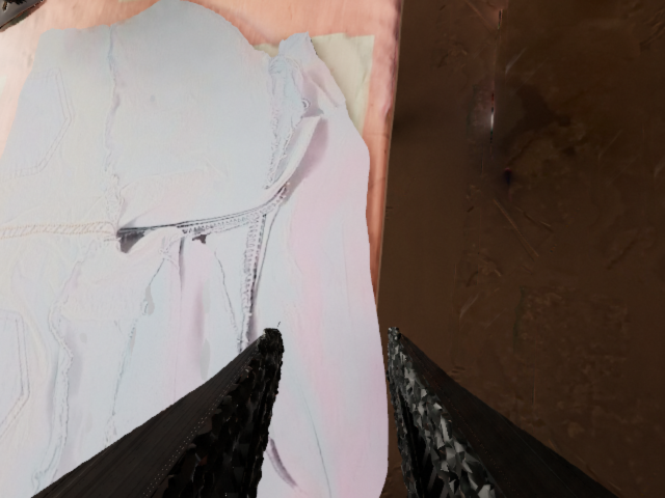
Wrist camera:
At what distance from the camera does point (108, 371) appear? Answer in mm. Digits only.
177

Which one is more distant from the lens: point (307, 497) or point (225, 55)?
point (225, 55)

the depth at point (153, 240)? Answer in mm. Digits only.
188

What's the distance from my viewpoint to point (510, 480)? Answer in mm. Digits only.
36

